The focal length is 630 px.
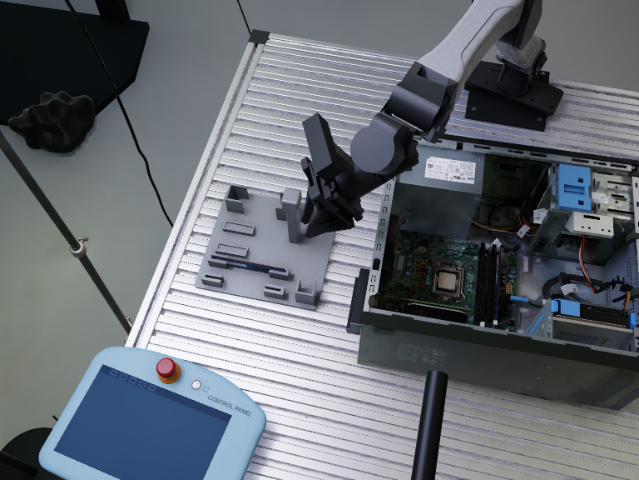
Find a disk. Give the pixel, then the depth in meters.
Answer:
(557, 312), 0.913 meters

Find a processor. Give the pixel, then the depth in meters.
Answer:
[447, 281], 1.086 meters

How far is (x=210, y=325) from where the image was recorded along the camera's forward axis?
3.543 ft

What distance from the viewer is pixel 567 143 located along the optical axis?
1265 millimetres

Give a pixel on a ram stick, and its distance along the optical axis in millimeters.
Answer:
(241, 265), 1111 millimeters

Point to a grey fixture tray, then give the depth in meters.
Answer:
(258, 238), 1.156 meters

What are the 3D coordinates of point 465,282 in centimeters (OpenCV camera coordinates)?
(25.3, 7.4, 109.2)

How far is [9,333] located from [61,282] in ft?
0.706

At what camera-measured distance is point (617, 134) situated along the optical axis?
1275mm

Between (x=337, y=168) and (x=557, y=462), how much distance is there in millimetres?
575

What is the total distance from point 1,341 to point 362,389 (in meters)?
1.395

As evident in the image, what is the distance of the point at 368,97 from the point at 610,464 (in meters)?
0.822

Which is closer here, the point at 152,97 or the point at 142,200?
the point at 142,200

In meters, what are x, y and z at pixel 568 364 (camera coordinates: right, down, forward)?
(0.346, 0.173, 0.878)

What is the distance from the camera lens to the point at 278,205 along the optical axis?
3.908 feet

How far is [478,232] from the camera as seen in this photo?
1.152 meters

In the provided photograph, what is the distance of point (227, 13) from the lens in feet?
8.711

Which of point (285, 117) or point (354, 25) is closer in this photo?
point (285, 117)

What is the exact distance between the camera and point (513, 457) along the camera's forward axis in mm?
966

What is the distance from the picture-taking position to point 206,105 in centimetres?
240.5

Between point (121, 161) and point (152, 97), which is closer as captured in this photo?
point (121, 161)
